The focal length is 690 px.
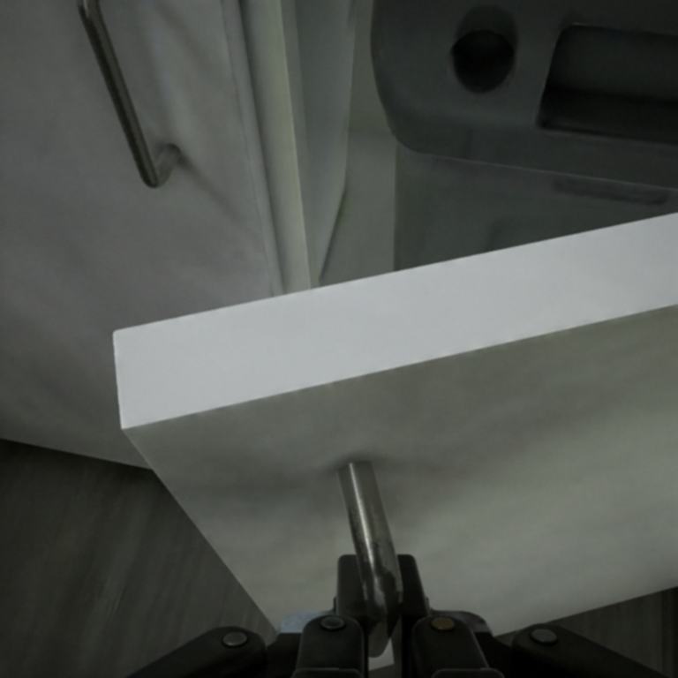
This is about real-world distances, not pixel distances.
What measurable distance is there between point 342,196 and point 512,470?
87.4 centimetres

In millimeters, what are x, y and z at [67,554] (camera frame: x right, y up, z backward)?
(-356, -283, -901)

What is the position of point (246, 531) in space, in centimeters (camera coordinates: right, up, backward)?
(-2.3, -4.8, -17.3)

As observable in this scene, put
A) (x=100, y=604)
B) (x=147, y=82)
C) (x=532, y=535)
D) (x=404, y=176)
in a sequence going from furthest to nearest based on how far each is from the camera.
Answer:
(x=100, y=604)
(x=404, y=176)
(x=147, y=82)
(x=532, y=535)

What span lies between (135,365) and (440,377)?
0.052 m

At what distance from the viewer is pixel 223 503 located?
15.0cm

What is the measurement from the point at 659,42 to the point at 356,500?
0.855 ft

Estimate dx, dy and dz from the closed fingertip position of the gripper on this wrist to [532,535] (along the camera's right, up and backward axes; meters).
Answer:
(0.068, -0.012, -0.094)

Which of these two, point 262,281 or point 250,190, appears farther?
point 262,281

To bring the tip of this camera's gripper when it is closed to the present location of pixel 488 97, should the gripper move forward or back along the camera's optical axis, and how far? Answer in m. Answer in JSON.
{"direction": "forward", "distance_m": 0.127}

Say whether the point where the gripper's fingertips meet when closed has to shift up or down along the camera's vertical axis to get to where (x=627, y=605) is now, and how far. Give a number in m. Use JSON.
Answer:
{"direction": "down", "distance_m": 0.267}

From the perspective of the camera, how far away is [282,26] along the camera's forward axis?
28.3 cm

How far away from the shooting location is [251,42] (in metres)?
0.293

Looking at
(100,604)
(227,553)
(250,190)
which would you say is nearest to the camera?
(227,553)

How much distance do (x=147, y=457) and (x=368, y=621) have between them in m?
0.063

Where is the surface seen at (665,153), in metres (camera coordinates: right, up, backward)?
(0.146, 0.083, -0.307)

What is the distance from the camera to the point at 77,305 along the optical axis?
498mm

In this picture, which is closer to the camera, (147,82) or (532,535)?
(532,535)

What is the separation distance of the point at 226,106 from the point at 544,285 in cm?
21.9

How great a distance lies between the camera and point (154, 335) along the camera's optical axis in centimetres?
11.6

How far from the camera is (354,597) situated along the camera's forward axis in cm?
15.2

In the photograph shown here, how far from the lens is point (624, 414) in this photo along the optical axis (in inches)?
6.49

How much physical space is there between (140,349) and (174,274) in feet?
1.075

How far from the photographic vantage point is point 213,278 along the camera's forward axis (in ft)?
1.400

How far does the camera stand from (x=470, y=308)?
11.8cm

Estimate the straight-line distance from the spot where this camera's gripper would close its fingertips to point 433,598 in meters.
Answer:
0.203
